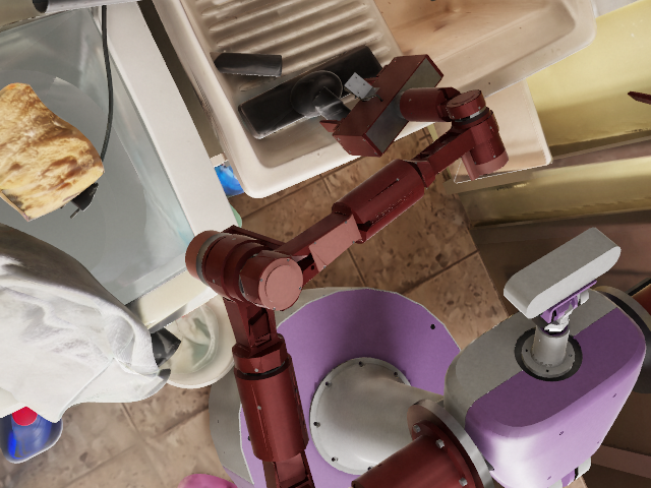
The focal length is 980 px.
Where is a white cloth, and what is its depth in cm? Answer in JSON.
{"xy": [45, 310], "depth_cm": 131.3}
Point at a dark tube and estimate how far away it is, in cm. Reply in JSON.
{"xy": [245, 63], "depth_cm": 153.0}
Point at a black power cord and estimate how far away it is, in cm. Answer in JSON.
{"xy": [111, 85], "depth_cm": 136.0}
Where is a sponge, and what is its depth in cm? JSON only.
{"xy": [45, 143], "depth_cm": 127.8}
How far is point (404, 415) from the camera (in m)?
1.815
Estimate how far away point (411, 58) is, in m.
1.434
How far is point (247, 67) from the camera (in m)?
1.531
